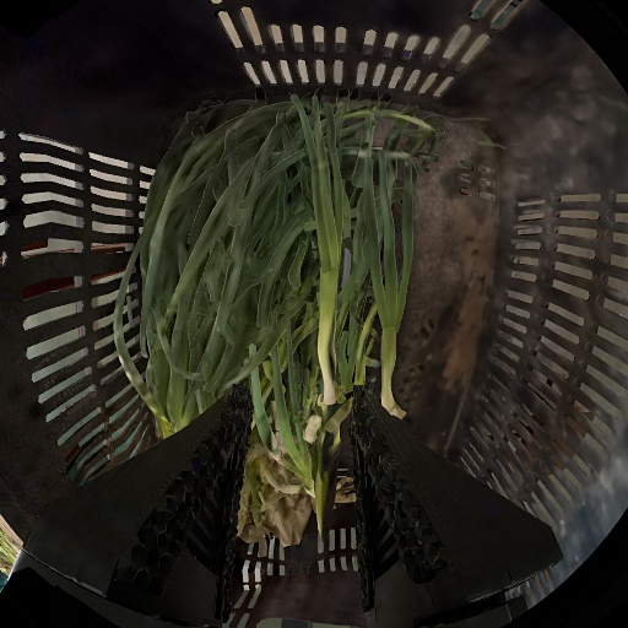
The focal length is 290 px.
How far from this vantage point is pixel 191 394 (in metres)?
0.231

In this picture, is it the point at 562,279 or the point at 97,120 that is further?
the point at 562,279

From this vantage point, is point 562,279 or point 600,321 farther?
point 562,279

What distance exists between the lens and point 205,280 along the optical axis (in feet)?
0.715

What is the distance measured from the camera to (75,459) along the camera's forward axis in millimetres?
147

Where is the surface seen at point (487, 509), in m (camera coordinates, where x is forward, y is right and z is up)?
(0.034, 0.028, -0.032)

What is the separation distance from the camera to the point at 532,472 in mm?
190

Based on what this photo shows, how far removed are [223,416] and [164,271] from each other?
0.206 metres

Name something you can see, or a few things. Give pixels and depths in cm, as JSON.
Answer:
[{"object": "large plastic crate", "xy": [150, 74], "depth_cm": 15.8}, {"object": "untrimmed onion handful", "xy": [232, 302], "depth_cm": 23.6}]

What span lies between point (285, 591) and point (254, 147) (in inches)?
20.09

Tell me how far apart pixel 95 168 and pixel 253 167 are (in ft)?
0.437

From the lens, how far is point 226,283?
22.5 centimetres

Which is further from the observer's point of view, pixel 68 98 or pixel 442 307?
pixel 442 307

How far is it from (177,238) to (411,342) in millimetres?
266

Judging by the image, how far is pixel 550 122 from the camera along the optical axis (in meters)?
0.161

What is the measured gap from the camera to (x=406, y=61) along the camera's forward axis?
0.167m

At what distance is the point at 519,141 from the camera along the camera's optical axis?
21.5cm

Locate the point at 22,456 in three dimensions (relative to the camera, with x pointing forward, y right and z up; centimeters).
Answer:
(9.7, -17.5, -8.6)
